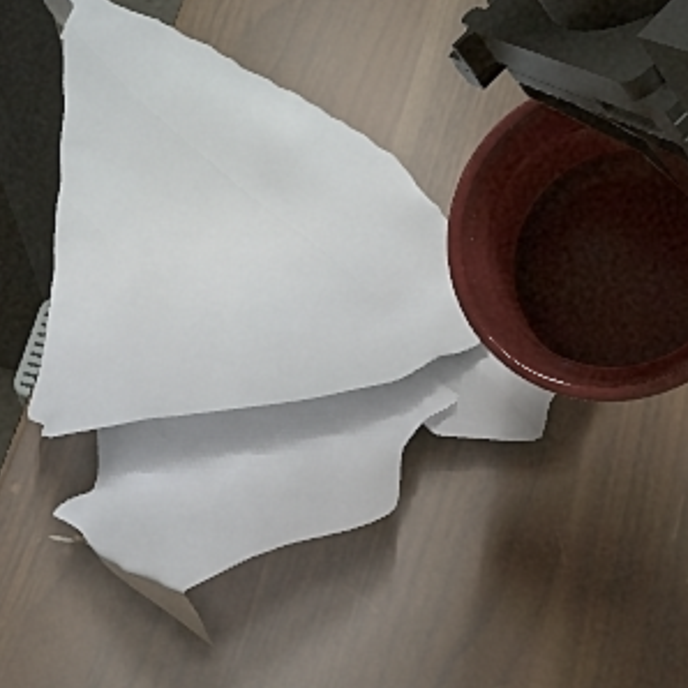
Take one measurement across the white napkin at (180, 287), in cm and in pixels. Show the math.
True size ≈ 16.7 cm
Edge pixels: (37, 379), (389, 154)
Apparent size = √((389 − 37)² + (379 − 154)²) = 418 px
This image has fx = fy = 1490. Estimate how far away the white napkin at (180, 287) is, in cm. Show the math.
Depth = focal length × true size ÷ apparent size = 1490 × 16.7 ÷ 418 = 59.5 cm
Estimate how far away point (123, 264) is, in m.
0.60
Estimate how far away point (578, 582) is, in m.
0.56
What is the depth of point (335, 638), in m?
0.55
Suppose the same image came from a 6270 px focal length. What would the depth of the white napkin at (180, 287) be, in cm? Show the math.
Depth = focal length × true size ÷ apparent size = 6270 × 16.7 ÷ 418 = 250.5 cm
